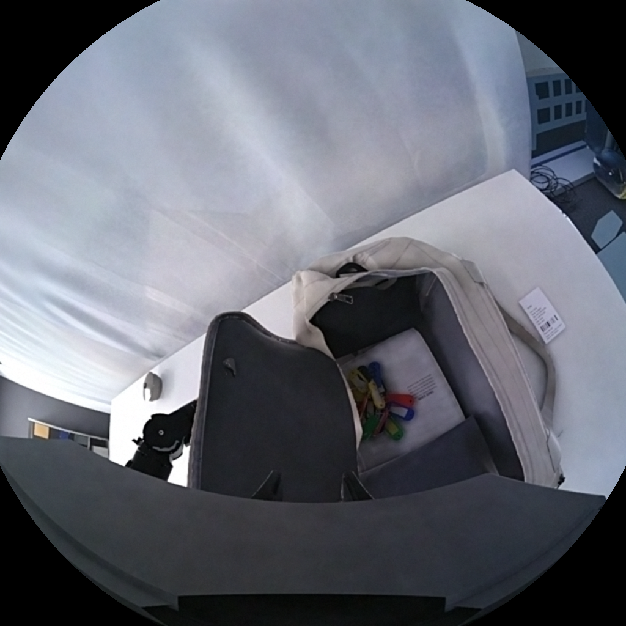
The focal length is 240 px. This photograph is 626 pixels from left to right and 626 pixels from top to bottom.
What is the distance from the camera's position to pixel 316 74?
253 millimetres

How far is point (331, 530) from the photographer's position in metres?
0.01

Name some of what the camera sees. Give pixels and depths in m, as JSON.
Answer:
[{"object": "white paper tag", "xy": [532, 306], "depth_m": 0.289}]

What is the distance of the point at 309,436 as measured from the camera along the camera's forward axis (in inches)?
10.07

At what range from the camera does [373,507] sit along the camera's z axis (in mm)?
20

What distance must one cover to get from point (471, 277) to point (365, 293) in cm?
14.7

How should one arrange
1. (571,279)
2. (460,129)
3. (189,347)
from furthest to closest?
(189,347), (460,129), (571,279)

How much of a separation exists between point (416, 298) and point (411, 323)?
0.131 feet

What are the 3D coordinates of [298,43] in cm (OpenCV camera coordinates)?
(-2.3, -41.4, 19.9)

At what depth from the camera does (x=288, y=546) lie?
13 millimetres

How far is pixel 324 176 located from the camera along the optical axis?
0.43 meters

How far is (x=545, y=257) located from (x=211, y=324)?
58.8cm

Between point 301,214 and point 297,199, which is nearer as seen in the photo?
point 297,199

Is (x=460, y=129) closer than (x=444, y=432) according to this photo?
No

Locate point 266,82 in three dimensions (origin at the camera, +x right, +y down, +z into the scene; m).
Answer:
(-0.076, -0.373, 0.255)

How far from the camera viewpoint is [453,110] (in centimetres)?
30.5

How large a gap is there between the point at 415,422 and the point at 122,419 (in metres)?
1.66

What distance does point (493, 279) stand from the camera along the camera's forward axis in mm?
351
